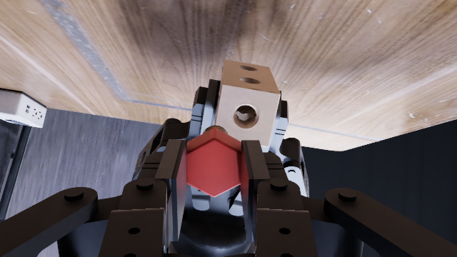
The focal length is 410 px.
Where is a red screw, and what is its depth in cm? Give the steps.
Location: (205, 151)
Edge pixels: (186, 161), (241, 161)
Apparent span = 241 - 186 = 55 px
Actual span ≈ 2.1 cm
Depth = focal length × actual span / apparent span = 410 × 2.1 / 55 = 15.7 cm
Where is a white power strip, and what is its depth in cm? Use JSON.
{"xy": [13, 111], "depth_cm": 74.8}
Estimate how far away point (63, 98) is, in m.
0.777
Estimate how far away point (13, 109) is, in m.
0.748
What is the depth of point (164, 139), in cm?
26.5
